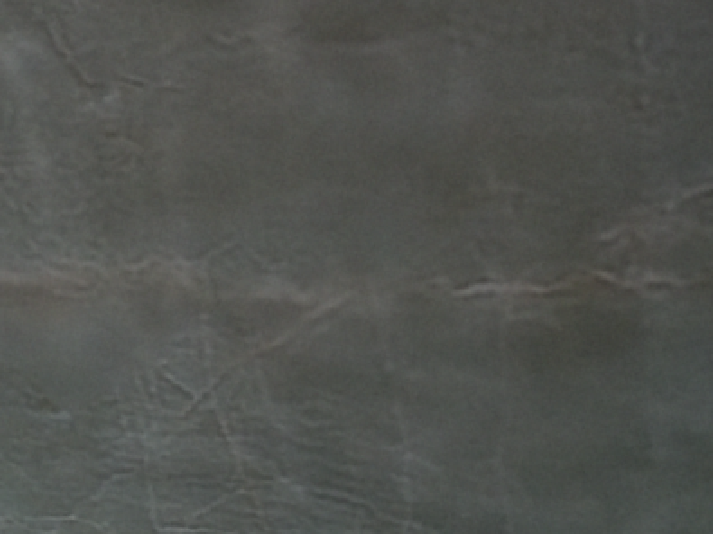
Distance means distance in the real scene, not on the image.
As the crow flies, pixel (92, 504) to pixel (522, 363) is six centimetres.
As the crow flies, pixel (130, 478) to pixel (598, 51) is nine centimetres.
As the crow flies, pixel (419, 24) to pixel (154, 44) is three centimetres.
